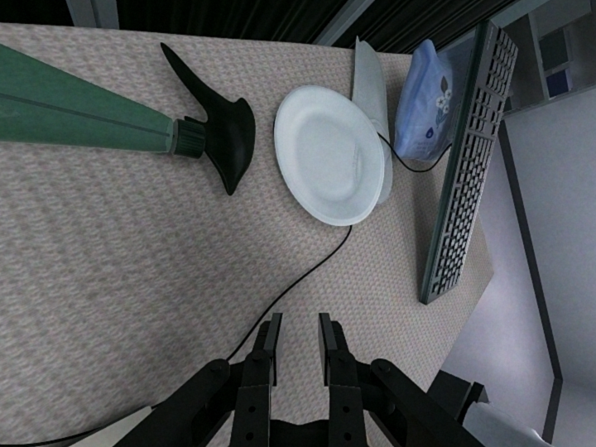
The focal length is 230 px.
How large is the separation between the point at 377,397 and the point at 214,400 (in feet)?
0.239

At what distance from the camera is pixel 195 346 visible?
8.69 inches

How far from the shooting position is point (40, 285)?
17.0 centimetres

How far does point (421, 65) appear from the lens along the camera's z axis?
34.0 cm

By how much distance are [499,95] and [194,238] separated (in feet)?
1.647

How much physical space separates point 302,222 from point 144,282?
17.2 centimetres

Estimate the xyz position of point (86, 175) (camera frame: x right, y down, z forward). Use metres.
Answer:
(-0.165, -0.038, 0.186)

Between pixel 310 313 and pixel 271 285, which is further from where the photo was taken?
pixel 310 313

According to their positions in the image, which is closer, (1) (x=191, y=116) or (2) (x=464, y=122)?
(1) (x=191, y=116)

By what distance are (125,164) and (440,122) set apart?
41.7cm

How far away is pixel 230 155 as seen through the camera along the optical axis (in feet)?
0.754

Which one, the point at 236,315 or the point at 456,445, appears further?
the point at 236,315

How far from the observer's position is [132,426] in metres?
0.186

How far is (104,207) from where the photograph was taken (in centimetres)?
19.1

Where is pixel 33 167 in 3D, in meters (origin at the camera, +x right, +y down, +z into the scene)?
(-0.189, -0.040, 0.171)

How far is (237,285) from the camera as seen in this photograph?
0.245 m

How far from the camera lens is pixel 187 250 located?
8.72 inches
